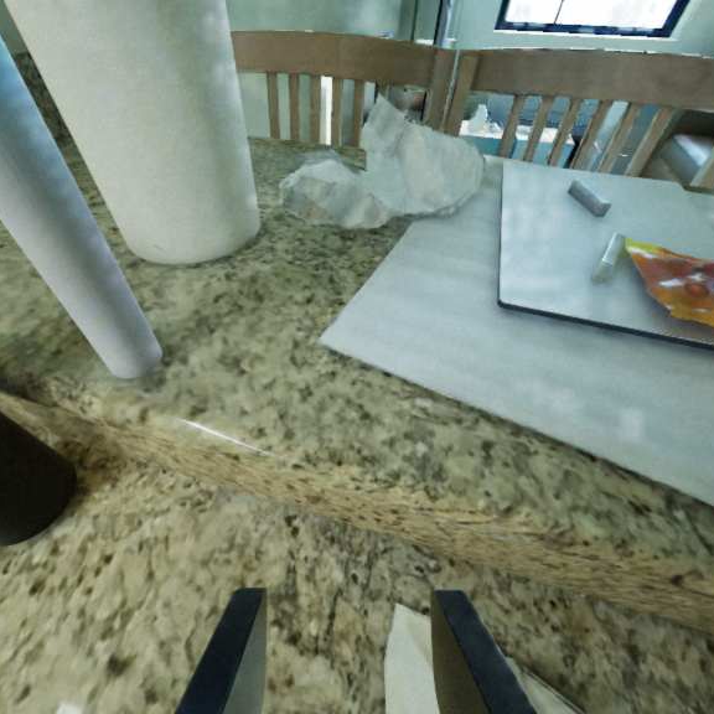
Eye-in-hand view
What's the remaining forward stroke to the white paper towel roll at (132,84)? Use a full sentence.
The fingertips would draw even with the white paper towel roll at (132,84) after a forward move of 12.4cm.
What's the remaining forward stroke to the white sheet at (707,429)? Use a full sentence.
The fingertips would draw even with the white sheet after a forward move of 12.9cm.
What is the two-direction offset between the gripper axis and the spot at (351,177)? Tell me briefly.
You'd move 1.3cm right and 24.7cm up.
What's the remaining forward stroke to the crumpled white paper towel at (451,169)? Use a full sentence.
The fingertips would draw even with the crumpled white paper towel at (451,169) after a forward move of 27.2cm.
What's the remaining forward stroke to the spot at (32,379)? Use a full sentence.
The fingertips would draw even with the spot at (32,379) after a forward move of 15.9cm.
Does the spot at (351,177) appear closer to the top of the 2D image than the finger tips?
Yes.
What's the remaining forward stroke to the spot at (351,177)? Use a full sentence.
The fingertips would draw even with the spot at (351,177) after a forward move of 23.0cm.
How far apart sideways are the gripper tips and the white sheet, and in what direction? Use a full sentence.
The TCP must translate sideways to align with the white sheet, by 21.5cm right.
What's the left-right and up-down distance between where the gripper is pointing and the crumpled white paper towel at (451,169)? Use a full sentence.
The lateral and vertical move bringing the gripper in line with the crumpled white paper towel at (451,169) is 12.2cm right and 28.4cm up.
